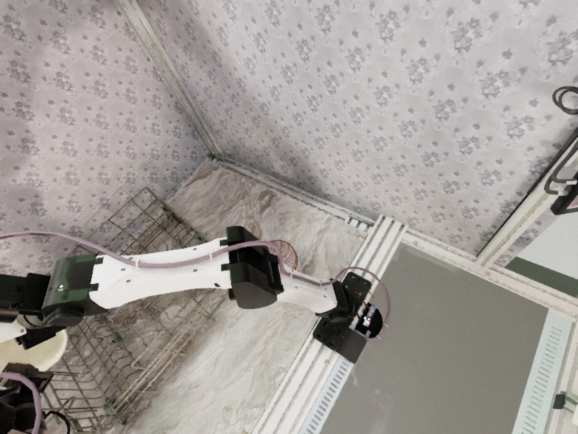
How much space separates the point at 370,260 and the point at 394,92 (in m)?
0.470

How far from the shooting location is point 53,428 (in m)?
0.784

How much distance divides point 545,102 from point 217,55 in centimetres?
69.4

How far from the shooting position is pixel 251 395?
72.9cm

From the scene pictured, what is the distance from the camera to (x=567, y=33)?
13.90 inches

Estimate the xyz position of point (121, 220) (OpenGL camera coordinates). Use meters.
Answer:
(-0.583, -0.012, -1.025)

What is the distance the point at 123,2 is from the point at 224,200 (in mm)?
607

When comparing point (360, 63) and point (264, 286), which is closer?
point (264, 286)

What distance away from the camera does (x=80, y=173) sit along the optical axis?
858mm

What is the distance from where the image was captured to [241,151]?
112.9cm

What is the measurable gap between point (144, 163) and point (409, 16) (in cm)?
89.5

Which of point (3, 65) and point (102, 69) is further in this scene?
point (102, 69)

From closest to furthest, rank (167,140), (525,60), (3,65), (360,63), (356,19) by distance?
(525,60)
(356,19)
(360,63)
(3,65)
(167,140)

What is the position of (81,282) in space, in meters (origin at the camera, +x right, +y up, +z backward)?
(-0.268, -0.084, -0.381)

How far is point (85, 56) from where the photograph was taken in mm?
757

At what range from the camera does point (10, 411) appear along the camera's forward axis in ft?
1.360

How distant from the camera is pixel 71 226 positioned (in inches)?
35.32
